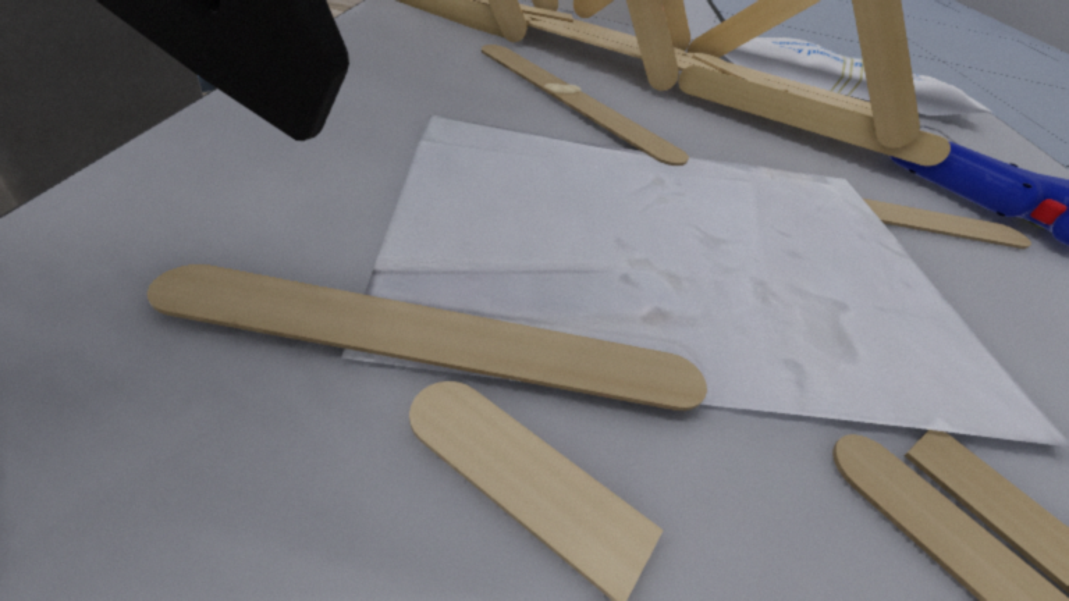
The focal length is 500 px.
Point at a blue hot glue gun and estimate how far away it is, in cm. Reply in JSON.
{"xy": [965, 174], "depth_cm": 26.6}
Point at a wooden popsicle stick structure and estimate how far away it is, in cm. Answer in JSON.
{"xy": [739, 89], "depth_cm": 29.4}
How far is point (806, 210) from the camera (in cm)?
22.5
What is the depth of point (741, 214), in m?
0.214
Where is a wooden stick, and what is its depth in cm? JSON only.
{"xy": [390, 330], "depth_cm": 13.6}
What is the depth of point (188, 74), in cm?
43.8
